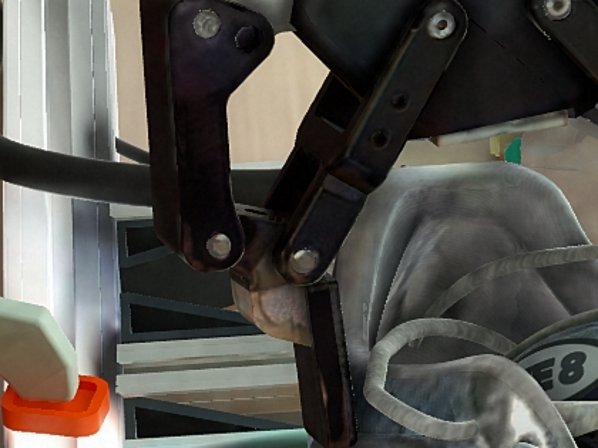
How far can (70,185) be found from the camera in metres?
2.066

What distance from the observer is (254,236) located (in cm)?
108.2

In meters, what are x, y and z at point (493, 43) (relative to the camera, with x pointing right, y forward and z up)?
(0.041, 1.084, 0.038)

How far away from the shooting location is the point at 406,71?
1073 mm

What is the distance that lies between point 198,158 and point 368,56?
0.042 m

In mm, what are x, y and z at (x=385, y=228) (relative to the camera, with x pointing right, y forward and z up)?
(19, 1127, -1)

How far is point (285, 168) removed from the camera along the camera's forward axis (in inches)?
43.31

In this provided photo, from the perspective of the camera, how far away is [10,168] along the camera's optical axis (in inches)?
82.03

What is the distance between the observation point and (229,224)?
3.525ft

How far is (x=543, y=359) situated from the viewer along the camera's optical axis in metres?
1.077

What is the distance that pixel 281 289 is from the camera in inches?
42.77

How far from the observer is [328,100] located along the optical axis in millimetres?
1101

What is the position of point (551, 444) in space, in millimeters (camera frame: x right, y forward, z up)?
(52, 1052, -45)
